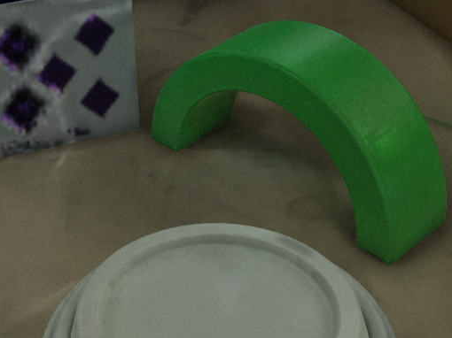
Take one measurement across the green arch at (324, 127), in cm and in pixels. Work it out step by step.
True span ≈ 12.5 cm
Endpoints: (193, 58), (446, 192)
Apparent span = √((446 − 193)² + (192 − 58)²) = 286 px
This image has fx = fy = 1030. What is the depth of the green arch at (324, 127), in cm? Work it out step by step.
Distance from the camera = focal length × true span ÷ apparent span = 1030 × 12.5 ÷ 286 = 45.0 cm
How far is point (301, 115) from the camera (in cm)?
42.9
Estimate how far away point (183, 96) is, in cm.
47.9
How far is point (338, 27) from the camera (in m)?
0.590
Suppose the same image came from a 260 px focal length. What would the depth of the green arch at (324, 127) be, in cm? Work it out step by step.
Distance from the camera = focal length × true span ÷ apparent span = 260 × 12.5 ÷ 286 = 11.4 cm
